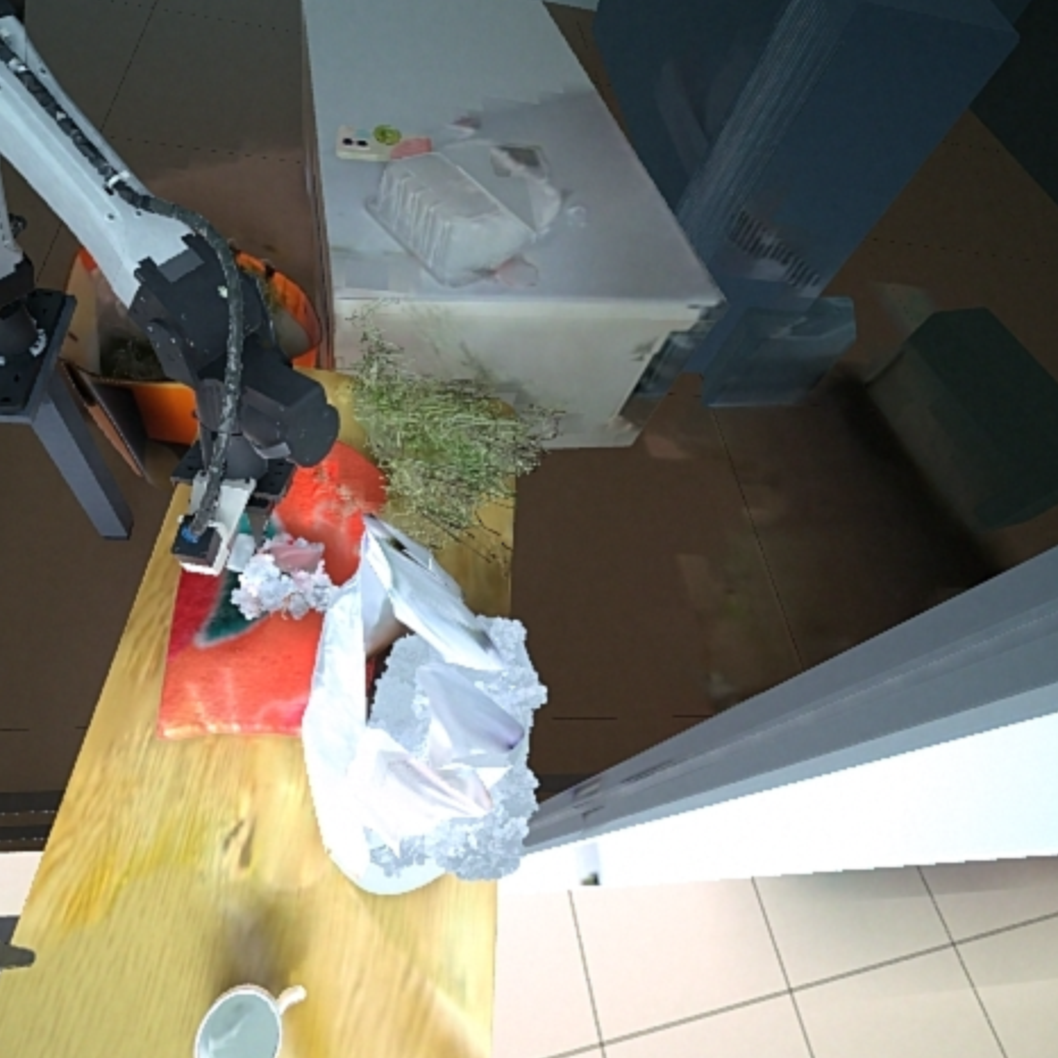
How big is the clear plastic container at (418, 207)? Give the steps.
True size ≈ 21.9 cm
Opposite edges: (388, 164), (496, 263)
Size in the image = sqrt((496 - 388)^2 + (263 - 164)^2) = 147 px
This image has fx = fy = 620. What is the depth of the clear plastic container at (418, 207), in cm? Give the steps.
Distance from the camera = focal length * true size / size in the image = 620 * 21.9 / 147 = 92.4 cm
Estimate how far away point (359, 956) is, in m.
0.527
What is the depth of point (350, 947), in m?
0.529
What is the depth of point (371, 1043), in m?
0.500
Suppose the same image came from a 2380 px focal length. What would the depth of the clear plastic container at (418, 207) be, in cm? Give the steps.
Distance from the camera = focal length * true size / size in the image = 2380 * 21.9 / 147 = 354.6 cm
